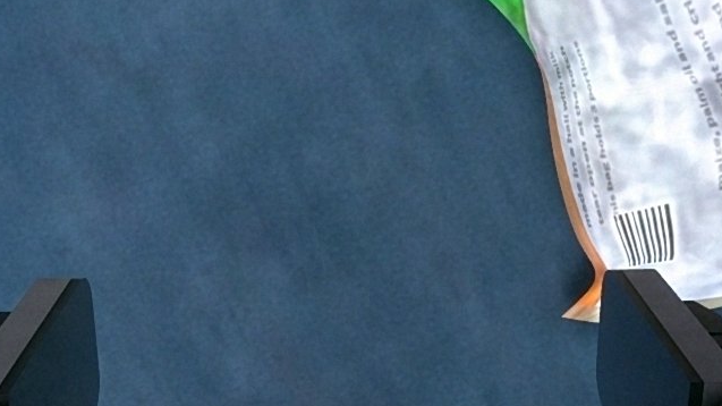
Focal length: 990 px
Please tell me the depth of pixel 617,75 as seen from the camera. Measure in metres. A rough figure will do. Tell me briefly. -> About 0.24 metres from the camera.
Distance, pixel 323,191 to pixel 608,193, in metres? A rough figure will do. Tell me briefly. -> The distance is about 0.09 metres.
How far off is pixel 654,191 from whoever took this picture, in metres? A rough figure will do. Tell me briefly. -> Its depth is about 0.24 metres.
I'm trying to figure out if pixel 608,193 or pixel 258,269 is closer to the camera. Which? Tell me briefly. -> Pixel 608,193 is closer.
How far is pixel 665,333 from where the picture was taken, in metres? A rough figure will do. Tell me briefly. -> It's about 0.12 metres away.
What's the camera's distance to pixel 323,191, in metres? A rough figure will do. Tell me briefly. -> Pixel 323,191 sits about 0.30 metres away.
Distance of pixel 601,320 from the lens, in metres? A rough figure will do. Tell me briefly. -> The camera is 0.15 metres from pixel 601,320.
